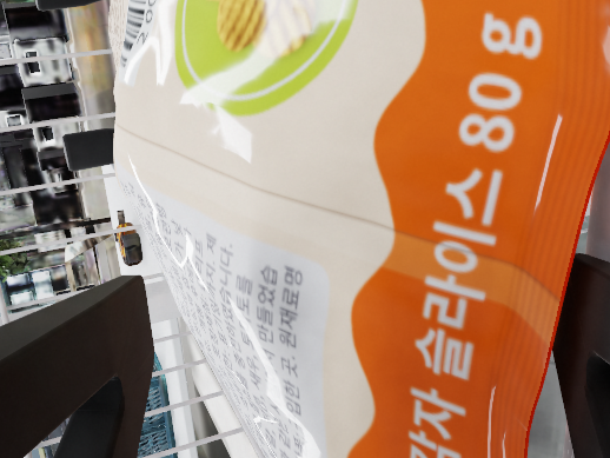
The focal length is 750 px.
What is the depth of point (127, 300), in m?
0.093
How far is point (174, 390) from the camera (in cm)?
139.0
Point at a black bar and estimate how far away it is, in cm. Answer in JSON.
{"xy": [79, 156], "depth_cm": 140.5}
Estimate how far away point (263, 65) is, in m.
0.112
